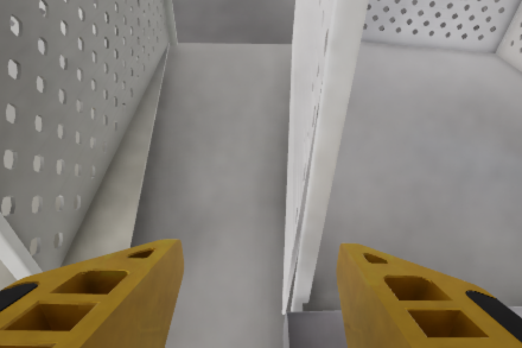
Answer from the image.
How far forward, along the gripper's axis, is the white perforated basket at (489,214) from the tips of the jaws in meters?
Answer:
0.083 metres.
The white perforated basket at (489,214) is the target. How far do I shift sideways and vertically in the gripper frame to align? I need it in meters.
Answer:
Right: 0.140 metres / down: 0.054 metres.
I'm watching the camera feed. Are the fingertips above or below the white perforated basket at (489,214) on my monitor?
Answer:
Below.
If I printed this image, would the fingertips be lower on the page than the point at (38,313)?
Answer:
No.
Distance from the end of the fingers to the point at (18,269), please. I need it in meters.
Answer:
0.109 metres.
